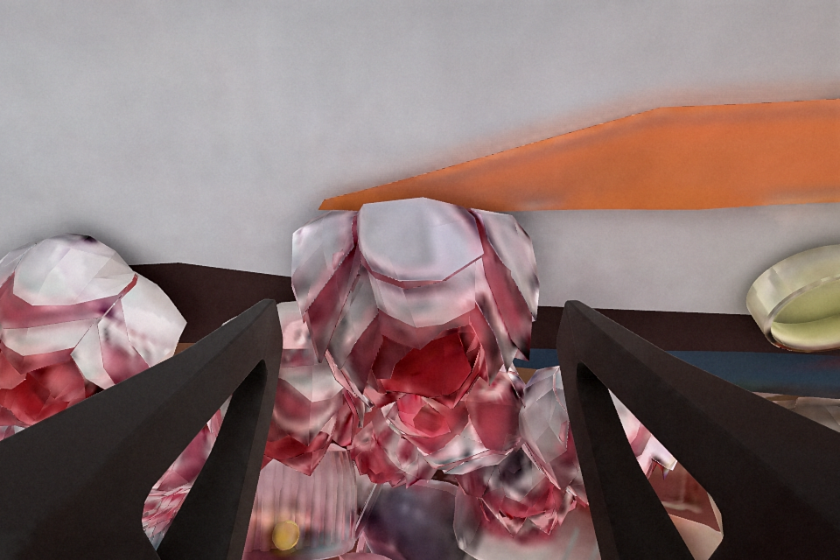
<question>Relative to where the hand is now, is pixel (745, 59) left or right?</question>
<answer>Right, I think.</answer>
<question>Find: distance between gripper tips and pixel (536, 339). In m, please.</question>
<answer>I estimate 0.059 meters.</answer>
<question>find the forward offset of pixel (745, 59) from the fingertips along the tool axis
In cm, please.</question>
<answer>Around 1.9 centimeters forward.</answer>
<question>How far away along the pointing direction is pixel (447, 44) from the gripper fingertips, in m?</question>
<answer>Approximately 0.019 meters.</answer>
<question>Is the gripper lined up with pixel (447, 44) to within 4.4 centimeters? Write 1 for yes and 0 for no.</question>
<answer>0</answer>
